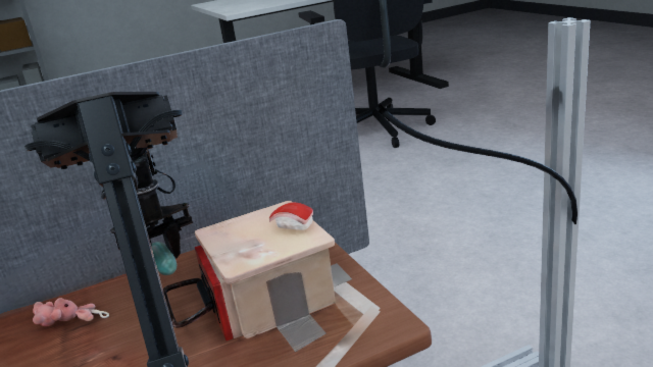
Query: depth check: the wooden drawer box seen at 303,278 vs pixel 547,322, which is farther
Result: The farther one is the wooden drawer box seen at 303,278.
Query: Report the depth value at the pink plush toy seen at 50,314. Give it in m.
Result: It's about 0.87 metres away.
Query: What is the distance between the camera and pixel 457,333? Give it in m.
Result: It's about 1.79 metres away.
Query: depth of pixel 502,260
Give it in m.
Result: 2.11 metres from the camera.
